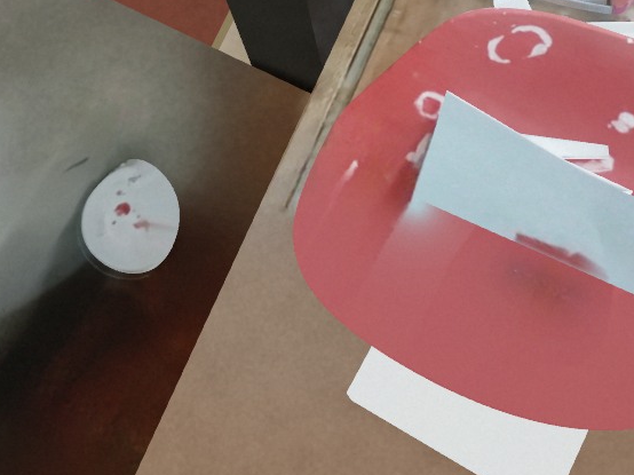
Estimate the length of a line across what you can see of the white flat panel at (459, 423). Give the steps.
Real span ≈ 20.1 cm
Endpoints: (354, 376), (568, 473)
Apparent span = sqrt((568 - 354)^2 + (473 - 376)^2) = 235 px
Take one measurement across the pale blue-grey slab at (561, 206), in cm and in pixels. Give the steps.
Real span ≈ 9.0 cm
Endpoints: (541, 253), (579, 167)
Apparent span = sqrt((579 - 541)^2 + (253 - 167)^2) = 94 px
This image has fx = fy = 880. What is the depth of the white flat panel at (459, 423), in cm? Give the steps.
Distance from the camera = focal length * real span / apparent span = 880 * 20.1 / 235 = 75.3 cm
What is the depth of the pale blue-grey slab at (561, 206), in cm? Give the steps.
Distance from the camera = focal length * real span / apparent span = 880 * 9.0 / 94 = 84.3 cm
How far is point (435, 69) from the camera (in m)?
0.907
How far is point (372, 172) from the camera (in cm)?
87.2
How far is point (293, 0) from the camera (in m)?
1.168
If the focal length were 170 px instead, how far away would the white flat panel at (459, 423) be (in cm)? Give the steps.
Distance from the camera = focal length * real span / apparent span = 170 * 20.1 / 235 = 14.5 cm
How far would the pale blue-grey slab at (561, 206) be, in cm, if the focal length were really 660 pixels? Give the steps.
Distance from the camera = focal length * real span / apparent span = 660 * 9.0 / 94 = 63.2 cm
